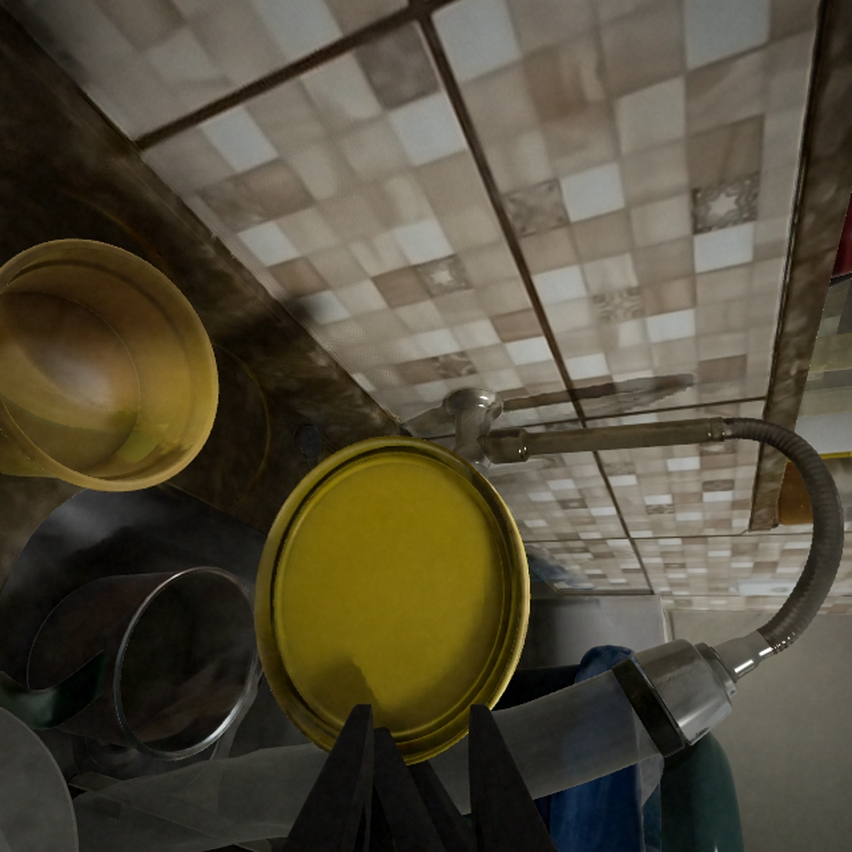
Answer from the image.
1. For alignment with the surface at column 93, row 405, would you move the gripper left or right?
left
2. Say the move that gets the fingers lined up with the yellow tub @ column 129, row 330. Give it in inches. Use signs: + is right and down.
-6.4, -0.8
3. how much to move the arm left or right and up or down so it lines up with the surface at column 119, row 278
Give it in inches. Use signs: + is right and down.
-5.9, -2.0
4. find the forward offset of the yellow tub lid from the fingertips along the gripper's pointing direction
Give it in inches.
3.6
5. Determine whether the flexible gooseneck tap @ column 699, row 700 is within 15 inches of the end-effector fingertips.
yes
